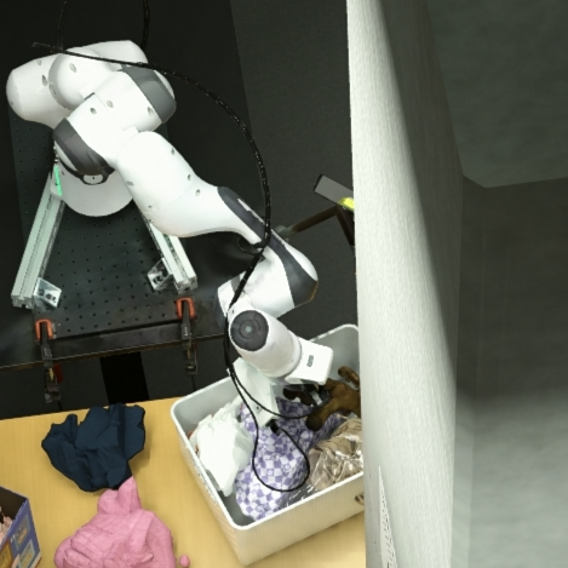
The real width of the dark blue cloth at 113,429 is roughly 0.2 meters.
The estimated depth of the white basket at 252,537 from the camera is 4.2 meters.
